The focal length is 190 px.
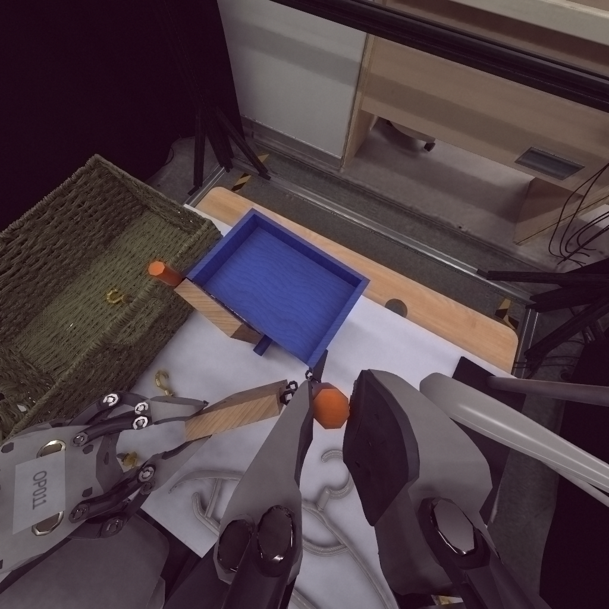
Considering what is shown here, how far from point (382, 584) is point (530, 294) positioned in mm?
1430

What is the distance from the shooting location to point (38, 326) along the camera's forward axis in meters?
0.361

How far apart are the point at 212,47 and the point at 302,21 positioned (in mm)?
424

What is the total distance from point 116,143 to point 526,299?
2.347 m

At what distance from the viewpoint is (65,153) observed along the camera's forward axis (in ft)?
2.772

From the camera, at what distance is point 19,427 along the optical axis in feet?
0.715

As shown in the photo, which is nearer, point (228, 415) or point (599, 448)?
point (228, 415)

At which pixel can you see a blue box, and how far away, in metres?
[259,285], 0.230 metres

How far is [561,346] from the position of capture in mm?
989

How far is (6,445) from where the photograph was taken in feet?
0.394

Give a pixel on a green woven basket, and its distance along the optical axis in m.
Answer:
[68, 394], 0.246 m

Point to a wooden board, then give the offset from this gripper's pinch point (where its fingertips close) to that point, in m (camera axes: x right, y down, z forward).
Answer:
(199,303), offset (-0.123, -0.040, 0.107)

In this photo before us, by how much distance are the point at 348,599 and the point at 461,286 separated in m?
1.277

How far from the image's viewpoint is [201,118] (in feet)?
3.289

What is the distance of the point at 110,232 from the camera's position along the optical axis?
1.330 feet

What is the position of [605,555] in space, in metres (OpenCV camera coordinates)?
(1.053, 0.876, 0.656)

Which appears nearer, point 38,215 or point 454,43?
point 38,215

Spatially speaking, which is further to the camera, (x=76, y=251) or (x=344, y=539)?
(x=76, y=251)

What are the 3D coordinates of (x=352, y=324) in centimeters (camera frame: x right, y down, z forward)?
(9.6, 4.0, 37.6)

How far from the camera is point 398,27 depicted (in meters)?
0.527
